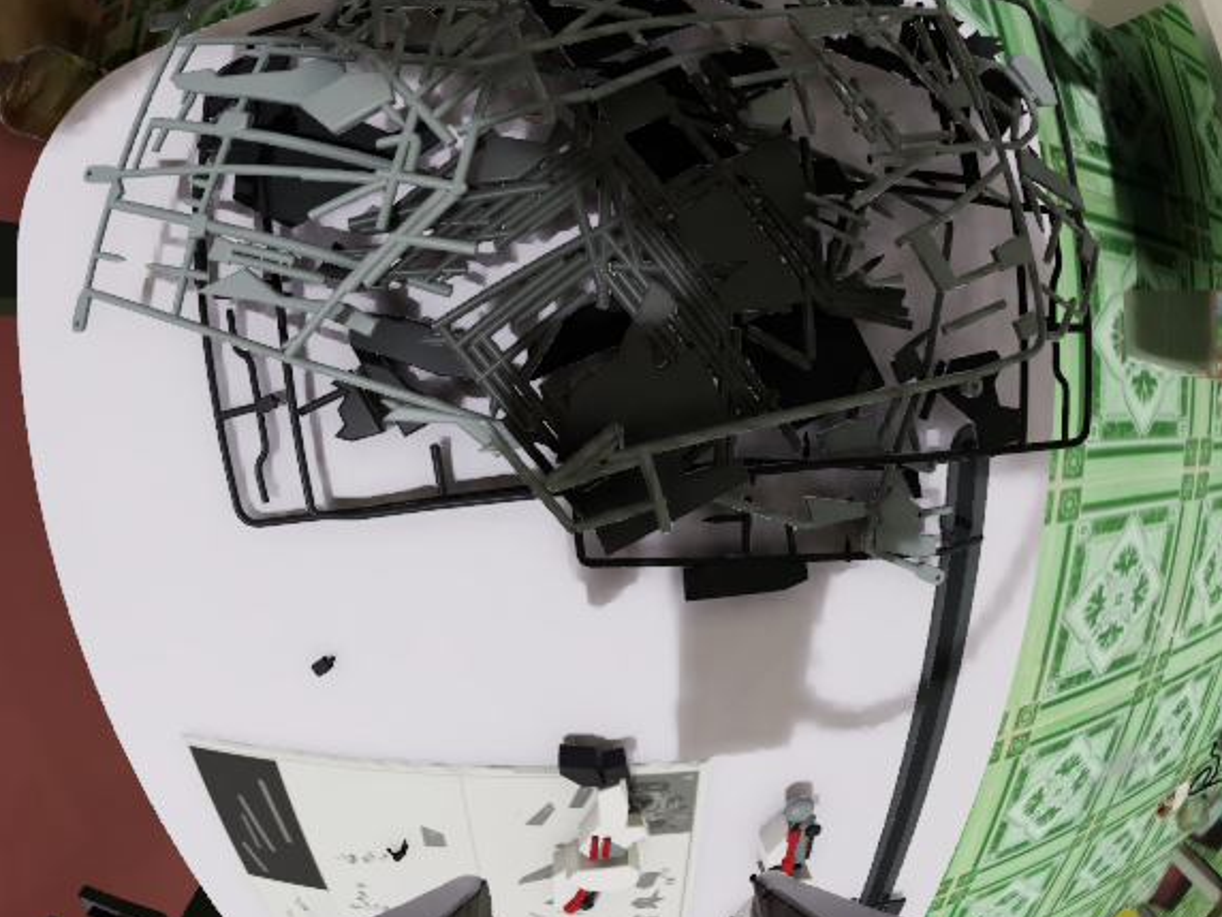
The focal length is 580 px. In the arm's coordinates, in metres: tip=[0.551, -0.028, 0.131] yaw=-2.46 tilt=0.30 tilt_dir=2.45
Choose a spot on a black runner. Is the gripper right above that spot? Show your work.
Black runner: at (362, 426)
Spot straight below the gripper: (598, 643)
Offset right in the image ≈ -0.066 m
Offset up in the image ≈ 0.070 m
Image right, in the arm's axes = (cos(yaw), sin(yaw)) = (cos(-2.46), sin(-2.46)) = (-0.777, -0.630)
Image up, in the arm's axes = (-sin(yaw), cos(yaw)) = (0.630, -0.777)
Move = offset right × image right + offset up × image up = -0.066 × (-0.777, -0.630) + 0.070 × (0.630, -0.777) = (0.095, -0.013) m
Goal = tip + move = (0.551, -0.028) + (0.095, -0.013) = (0.646, -0.041) m
Length of the move = √(0.095² + (-0.013)²) = 0.096 m
Lined up (within 0.02 m)? 0.096 ≥ 0.02, so no
